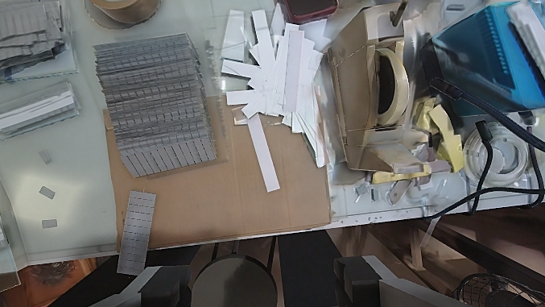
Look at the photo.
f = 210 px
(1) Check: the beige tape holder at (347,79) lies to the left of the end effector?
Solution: no
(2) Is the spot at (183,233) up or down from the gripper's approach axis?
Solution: In the end effector's frame, the vertical direction toward the spot at (183,233) is down.
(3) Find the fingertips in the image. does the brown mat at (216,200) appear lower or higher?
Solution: The brown mat at (216,200) is higher in the image.
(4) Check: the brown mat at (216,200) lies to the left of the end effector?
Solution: yes
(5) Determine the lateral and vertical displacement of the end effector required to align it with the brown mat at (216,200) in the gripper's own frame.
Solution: The gripper should go 0.077 metres left and 0.029 metres down.
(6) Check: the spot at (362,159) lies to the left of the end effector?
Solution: no
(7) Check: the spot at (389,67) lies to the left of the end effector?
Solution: no
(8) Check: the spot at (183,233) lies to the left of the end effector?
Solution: yes
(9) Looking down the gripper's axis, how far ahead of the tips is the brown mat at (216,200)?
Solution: Around 0.259 metres forward.
